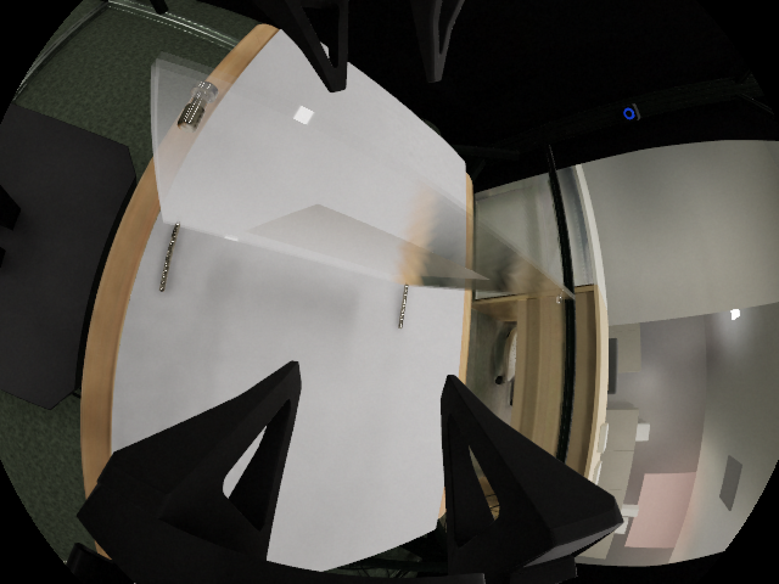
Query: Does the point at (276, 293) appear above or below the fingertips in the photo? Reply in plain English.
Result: In the photo, the point at (276, 293) is above the fingertips.
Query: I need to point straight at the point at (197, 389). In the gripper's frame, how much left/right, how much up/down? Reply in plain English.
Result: It's 174 millimeters left and 104 millimeters down in the gripper's frame.
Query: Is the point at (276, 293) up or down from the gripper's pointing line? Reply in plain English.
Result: To aim directly at the point at (276, 293), the end effector must shift, in its own frame, down.
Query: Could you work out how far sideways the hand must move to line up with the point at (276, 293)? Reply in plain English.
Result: It's 116 millimeters left.
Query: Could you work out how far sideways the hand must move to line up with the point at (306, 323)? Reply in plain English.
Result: It's 90 millimeters left.
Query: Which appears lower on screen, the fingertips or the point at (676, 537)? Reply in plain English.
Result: The point at (676, 537) is lower in the photo.
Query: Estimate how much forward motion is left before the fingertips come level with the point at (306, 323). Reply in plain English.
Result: Roughly 183 millimeters.
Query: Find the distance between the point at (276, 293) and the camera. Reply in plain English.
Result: Estimated at 295 millimeters.
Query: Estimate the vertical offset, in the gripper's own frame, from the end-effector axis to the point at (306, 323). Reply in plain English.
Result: The TCP, moving up or down in the gripper frame to center on the point at (306, 323), needs to go 96 millimeters down.
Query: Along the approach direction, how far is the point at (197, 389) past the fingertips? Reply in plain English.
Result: Approximately 72 millimeters.
